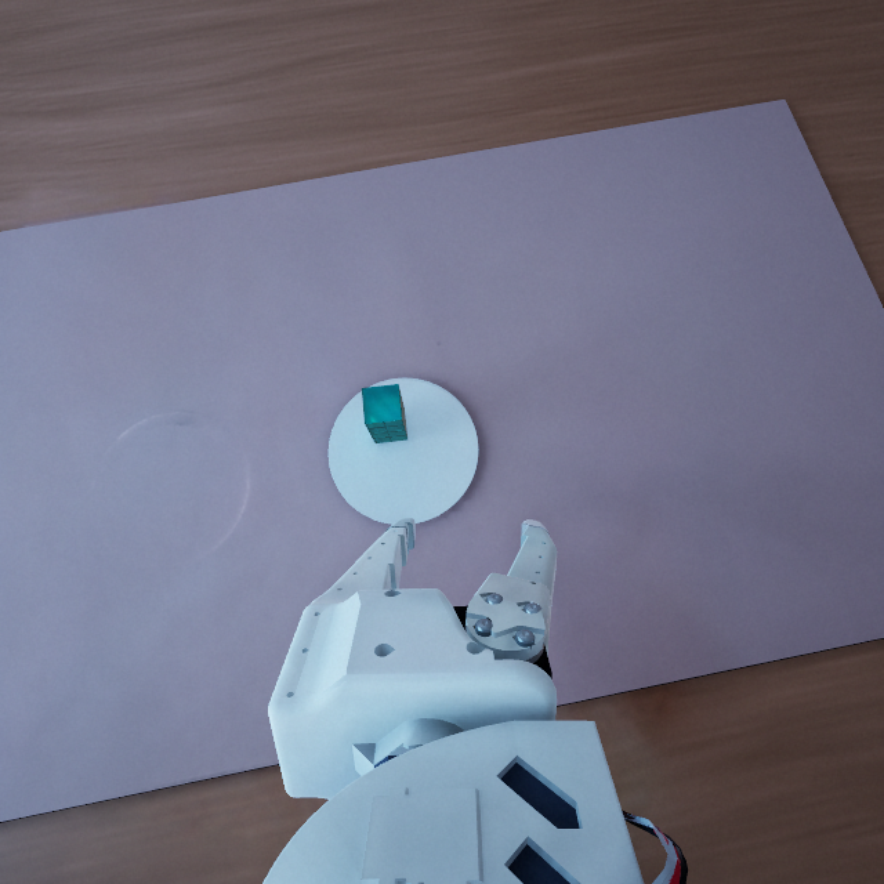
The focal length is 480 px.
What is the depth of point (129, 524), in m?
0.274
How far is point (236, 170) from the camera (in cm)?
34.0
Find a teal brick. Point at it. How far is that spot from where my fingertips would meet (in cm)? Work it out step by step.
Where the fingertips would meet: pixel (446, 524), depth: about 20.1 cm
Teal brick: pixel (379, 416), depth: about 24.4 cm
Ahead = object depth - fingertip depth = 24.4 - 20.1 = 4.3 cm
Right of the fingertips: about -3.4 cm
Down from the fingertips: about -4.8 cm
Straight-line distance = sqrt(ahead^2 + right^2 + down^2) = sqrt(4.3^2 + (-3.4)^2 + (-4.8)^2) = 7.3 cm
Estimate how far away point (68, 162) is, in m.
0.341
